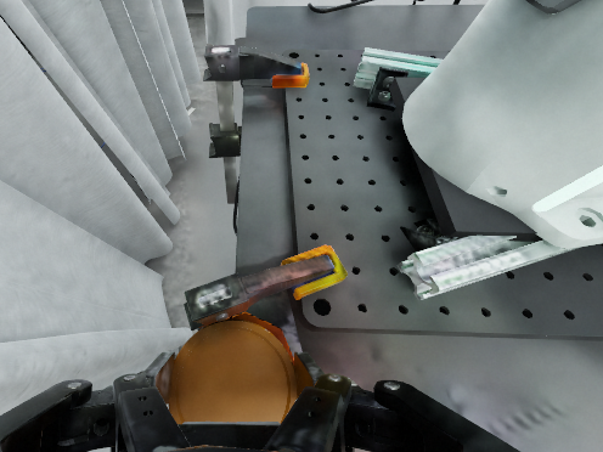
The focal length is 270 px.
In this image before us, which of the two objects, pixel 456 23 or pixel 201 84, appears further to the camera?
pixel 201 84

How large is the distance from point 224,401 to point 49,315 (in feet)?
1.243

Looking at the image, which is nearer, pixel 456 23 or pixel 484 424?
pixel 484 424

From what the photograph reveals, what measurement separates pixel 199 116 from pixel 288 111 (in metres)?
1.417

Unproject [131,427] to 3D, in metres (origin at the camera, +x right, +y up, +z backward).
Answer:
(-0.041, -0.048, -0.055)

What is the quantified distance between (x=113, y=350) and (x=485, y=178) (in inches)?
20.75

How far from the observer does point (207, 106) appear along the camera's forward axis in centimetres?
150.6

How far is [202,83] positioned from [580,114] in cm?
181.9

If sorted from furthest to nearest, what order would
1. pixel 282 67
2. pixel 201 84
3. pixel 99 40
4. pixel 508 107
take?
pixel 201 84
pixel 99 40
pixel 282 67
pixel 508 107

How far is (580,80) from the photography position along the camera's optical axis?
0.539 feet

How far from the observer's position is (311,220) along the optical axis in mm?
211

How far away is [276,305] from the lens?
0.617 ft

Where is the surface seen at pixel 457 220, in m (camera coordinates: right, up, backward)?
(0.088, 0.002, -0.200)

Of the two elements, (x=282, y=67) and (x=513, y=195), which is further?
(x=282, y=67)

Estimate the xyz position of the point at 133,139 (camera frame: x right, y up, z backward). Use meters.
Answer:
(-0.590, 0.299, -0.827)

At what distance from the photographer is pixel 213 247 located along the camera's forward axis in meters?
1.085

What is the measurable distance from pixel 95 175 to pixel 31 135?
155 millimetres

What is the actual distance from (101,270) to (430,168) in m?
0.687

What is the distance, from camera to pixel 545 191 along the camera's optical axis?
7.67 inches

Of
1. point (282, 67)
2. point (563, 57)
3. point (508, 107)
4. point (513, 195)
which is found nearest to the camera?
point (563, 57)

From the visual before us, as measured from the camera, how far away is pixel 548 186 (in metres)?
0.193

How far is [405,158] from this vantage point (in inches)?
10.36

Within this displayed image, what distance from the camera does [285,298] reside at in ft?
0.630
